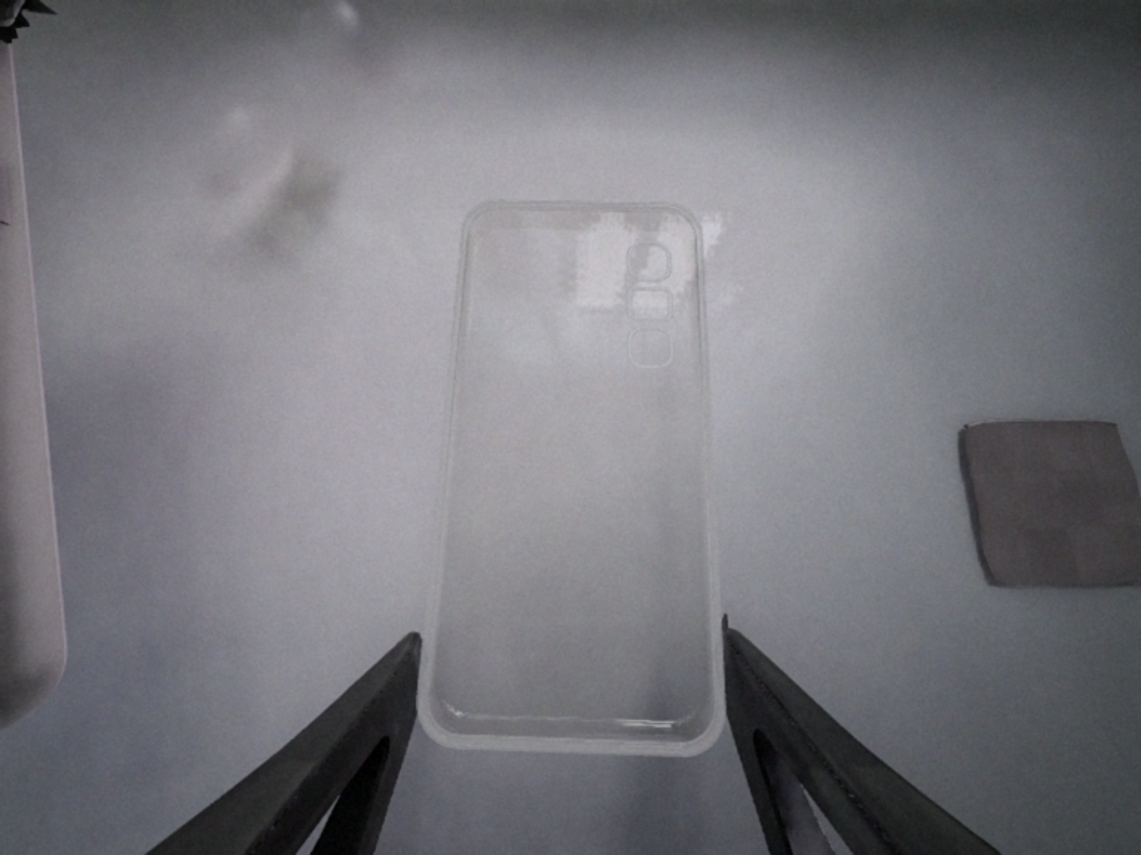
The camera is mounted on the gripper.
<question>distance from camera to the grey cloth (inches)? Format: JSON</question>
<answer>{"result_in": 5}</answer>
<question>How long is the clear phone case in actual size (inches)? Format: JSON</question>
<answer>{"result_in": 6}</answer>
<question>Test: the clear phone case width greater than 2in? Format: JSON</question>
<answer>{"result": true}</answer>
